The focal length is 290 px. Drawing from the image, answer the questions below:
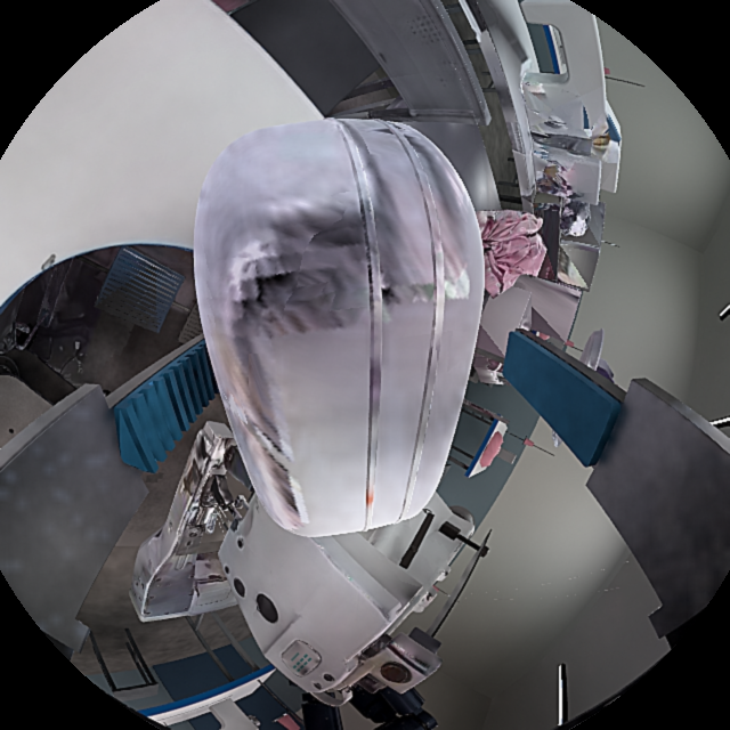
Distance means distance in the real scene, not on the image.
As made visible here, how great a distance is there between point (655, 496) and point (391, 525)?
1.077 feet

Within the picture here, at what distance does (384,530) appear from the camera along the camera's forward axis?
292 millimetres

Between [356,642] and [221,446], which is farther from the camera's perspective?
[221,446]

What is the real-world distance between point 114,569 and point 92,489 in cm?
177.2

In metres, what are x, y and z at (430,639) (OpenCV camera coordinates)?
(0.043, 0.180, 0.125)

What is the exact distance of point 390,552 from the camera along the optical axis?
10.29 inches

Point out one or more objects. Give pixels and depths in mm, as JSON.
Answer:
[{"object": "white rounded block", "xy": [334, 443], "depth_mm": 64}, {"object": "white sewing machine", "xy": [383, 572], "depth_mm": 151}]

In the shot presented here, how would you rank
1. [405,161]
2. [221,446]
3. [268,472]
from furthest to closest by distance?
[221,446], [268,472], [405,161]

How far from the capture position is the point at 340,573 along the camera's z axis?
5.12 inches

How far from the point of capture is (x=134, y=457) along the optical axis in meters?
0.043

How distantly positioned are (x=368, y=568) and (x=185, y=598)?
0.360 m

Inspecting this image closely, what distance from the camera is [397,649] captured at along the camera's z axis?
0.343 feet

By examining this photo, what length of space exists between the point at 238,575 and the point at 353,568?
0.100 m

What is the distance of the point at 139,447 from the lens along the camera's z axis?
0.044m

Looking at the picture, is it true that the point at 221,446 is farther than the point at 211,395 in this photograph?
Yes

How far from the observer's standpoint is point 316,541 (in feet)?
0.477

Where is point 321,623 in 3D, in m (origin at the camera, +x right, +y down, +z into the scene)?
(-0.026, 0.152, 0.120)

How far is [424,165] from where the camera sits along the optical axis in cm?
4.9
